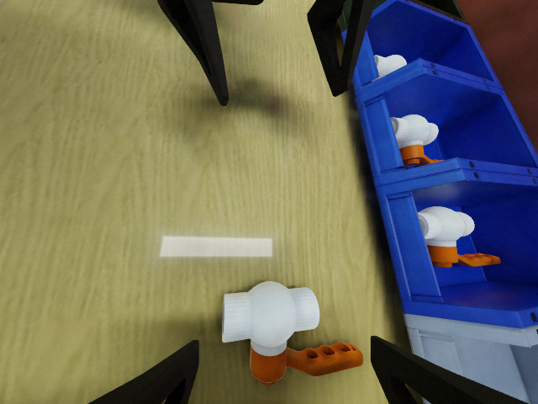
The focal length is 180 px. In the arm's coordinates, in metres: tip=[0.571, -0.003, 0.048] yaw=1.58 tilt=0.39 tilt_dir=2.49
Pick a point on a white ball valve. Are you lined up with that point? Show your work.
White ball valve: at (271, 302)
Going straight down, the gripper lands at: (271, 331)
Gap right in the image ≈ 0.001 m
Gap up in the image ≈ 0.016 m
Image right, in the arm's axes = (cos(yaw), sin(yaw)) = (cos(1.58), sin(1.58)) = (-0.009, 1.000)
Image up, in the arm's axes = (-sin(yaw), cos(yaw)) = (-1.000, -0.009)
Move = gap right · image right + gap up · image up = 0.001 · (-0.009, 1.000) + 0.016 · (-1.000, -0.009) = (-0.016, 0.001) m
Target = tip + move = (0.571, -0.003) + (-0.016, 0.001) = (0.555, -0.002) m
Distance to move = √((-0.016)² + 0.001²) = 0.016 m
Lined up (within 0.02 m)? 0.016 < 0.02, so yes
